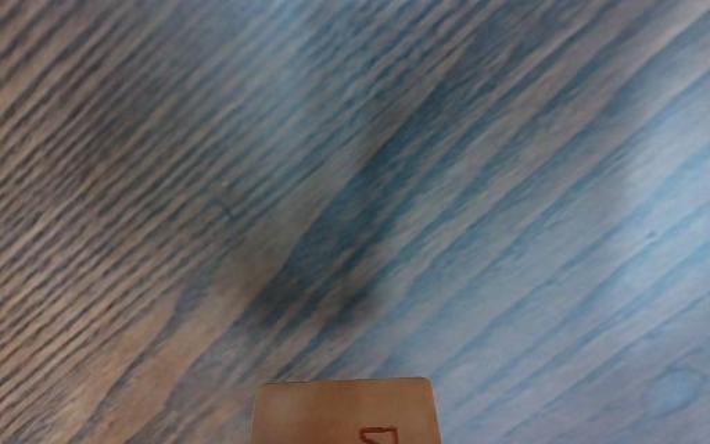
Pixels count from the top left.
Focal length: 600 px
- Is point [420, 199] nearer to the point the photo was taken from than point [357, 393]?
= nope
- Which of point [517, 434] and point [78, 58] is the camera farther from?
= point [517, 434]
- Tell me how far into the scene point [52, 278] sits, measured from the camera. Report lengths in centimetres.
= 13.9
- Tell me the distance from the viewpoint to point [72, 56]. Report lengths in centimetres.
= 11.9
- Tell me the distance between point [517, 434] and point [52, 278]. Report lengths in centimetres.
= 11.8
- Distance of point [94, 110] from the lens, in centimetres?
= 12.3
